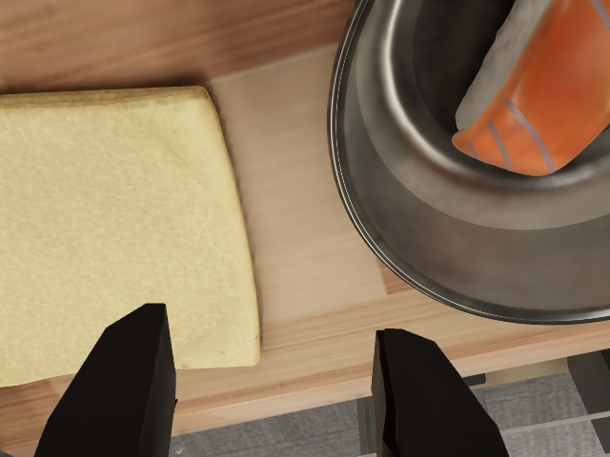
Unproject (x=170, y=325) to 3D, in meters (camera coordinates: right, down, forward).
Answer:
(-0.045, 0.032, 0.223)

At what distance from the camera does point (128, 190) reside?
0.191 metres

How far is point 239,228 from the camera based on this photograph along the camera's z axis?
0.201m

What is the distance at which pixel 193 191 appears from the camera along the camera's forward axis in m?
0.191

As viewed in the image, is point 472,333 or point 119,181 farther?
point 472,333

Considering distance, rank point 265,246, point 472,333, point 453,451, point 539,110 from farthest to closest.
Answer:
1. point 472,333
2. point 265,246
3. point 539,110
4. point 453,451

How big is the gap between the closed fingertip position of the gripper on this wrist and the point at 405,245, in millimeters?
45

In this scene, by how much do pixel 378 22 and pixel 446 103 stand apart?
3.1 cm

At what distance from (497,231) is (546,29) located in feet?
0.201

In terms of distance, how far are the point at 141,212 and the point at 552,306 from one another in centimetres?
11.7

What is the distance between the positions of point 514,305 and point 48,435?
0.113m

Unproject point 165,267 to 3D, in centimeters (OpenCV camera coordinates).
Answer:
(-4.4, 1.2, 20.7)

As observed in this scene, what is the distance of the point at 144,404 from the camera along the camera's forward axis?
11.2 centimetres

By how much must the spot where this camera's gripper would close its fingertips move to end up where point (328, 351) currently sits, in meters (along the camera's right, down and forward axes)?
(0.015, 0.018, 0.099)

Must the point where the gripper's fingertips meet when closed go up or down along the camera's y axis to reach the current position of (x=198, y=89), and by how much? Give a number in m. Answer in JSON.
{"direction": "up", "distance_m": 0.064}

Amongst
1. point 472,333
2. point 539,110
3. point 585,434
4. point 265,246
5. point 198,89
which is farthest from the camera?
point 585,434

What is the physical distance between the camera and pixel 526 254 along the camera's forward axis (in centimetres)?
18.2

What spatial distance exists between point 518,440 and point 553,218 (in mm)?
1146

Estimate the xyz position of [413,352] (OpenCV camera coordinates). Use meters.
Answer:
(0.020, 0.023, 0.125)

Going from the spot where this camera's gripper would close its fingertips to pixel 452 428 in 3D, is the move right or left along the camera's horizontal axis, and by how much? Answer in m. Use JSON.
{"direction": "right", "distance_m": 0.030}

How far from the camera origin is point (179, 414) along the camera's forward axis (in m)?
0.258

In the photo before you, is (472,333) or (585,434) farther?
(585,434)

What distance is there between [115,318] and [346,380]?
8.7cm

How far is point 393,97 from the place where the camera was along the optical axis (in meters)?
0.180

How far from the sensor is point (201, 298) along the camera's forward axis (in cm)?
21.6

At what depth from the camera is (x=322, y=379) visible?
0.247 metres

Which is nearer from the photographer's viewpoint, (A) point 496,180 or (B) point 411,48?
(B) point 411,48
